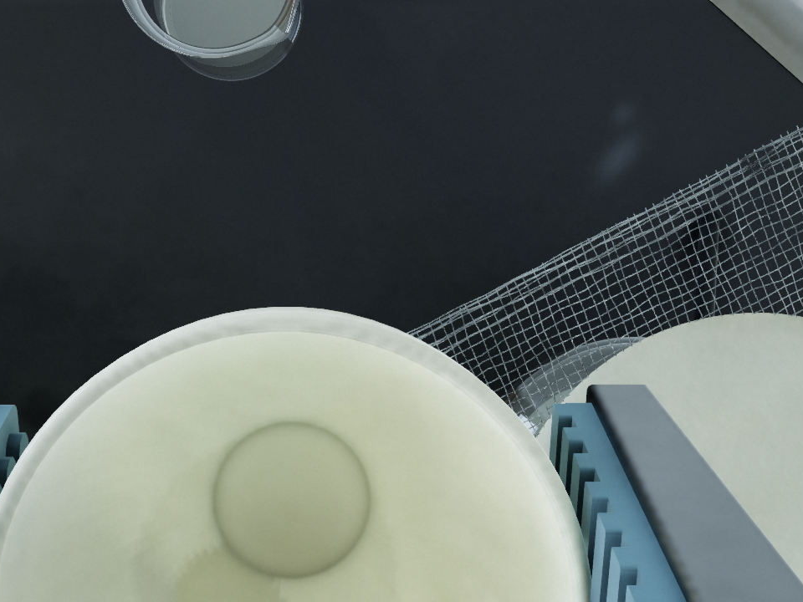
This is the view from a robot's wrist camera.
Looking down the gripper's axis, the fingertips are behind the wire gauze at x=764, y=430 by 13.8 cm.
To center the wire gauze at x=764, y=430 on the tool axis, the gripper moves 9.1 cm right and 5.9 cm down.
